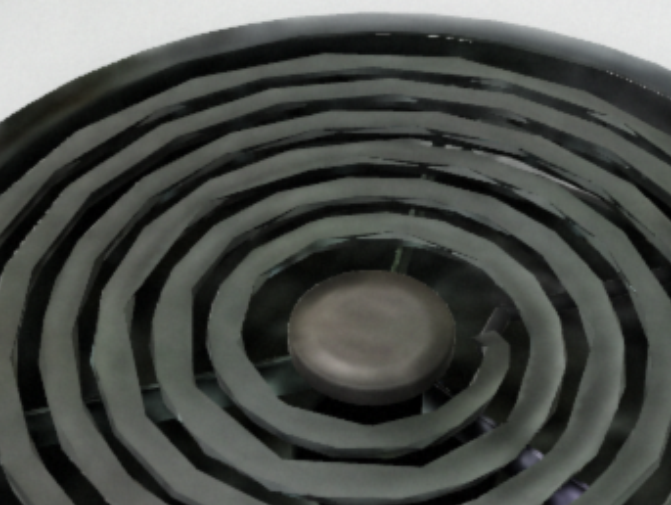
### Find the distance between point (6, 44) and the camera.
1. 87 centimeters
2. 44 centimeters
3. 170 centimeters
2.

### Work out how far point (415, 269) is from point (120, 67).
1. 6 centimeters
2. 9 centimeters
2.

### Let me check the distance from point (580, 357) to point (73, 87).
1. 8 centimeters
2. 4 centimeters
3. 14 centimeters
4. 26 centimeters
3.

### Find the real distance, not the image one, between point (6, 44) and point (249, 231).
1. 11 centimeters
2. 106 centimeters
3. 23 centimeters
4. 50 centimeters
1.

